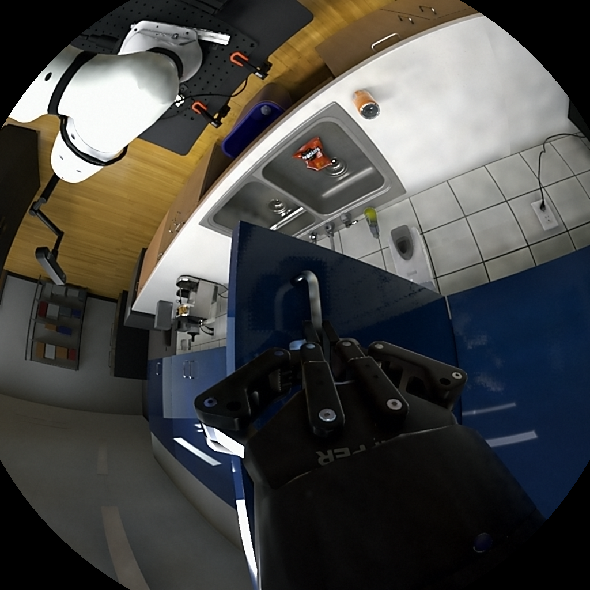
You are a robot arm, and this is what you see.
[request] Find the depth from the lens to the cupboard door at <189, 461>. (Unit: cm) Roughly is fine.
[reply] 114 centimetres from the camera.
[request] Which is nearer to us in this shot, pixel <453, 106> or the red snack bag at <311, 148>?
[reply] Pixel <453, 106>.
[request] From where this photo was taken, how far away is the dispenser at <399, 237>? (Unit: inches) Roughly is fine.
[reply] 32 inches, roughly.
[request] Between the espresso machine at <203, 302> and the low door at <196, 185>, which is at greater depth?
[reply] The espresso machine, I'd say.
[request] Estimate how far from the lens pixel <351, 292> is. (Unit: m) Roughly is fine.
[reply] Maybe 0.24 metres.
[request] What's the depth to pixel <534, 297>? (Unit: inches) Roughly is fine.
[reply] It's about 11 inches away.
